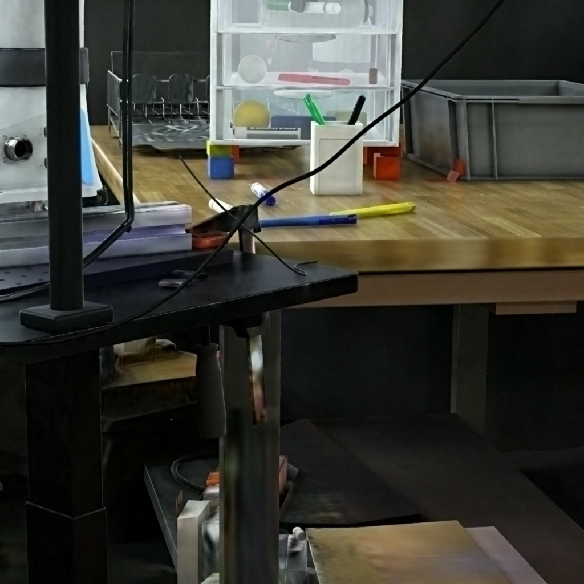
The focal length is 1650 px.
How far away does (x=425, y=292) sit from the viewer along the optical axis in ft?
6.271

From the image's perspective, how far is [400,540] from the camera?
2.307m

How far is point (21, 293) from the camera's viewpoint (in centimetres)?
143.9

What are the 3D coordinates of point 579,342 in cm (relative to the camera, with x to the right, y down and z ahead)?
(63.2, 11.1, 363.0)

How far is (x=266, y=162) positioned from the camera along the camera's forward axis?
2.642 metres

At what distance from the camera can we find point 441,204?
85.18 inches

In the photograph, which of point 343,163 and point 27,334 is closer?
point 27,334

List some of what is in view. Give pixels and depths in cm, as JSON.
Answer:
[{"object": "blue toy block", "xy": [216, 158], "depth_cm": 241.1}, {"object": "red toy block", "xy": [382, 163], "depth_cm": 242.0}]

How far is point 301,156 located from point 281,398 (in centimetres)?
90.2

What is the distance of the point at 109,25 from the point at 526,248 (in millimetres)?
1621

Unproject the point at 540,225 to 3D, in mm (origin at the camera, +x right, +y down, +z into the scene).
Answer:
(298, -80, 1982)

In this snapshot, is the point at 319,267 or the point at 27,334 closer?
the point at 27,334

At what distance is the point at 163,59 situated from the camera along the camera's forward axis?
9.832 ft

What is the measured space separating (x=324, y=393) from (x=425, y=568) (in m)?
1.348

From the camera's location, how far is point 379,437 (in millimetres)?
3273

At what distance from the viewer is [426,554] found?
2251 millimetres

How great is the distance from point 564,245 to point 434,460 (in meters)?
1.272

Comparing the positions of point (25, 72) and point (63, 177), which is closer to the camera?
point (63, 177)
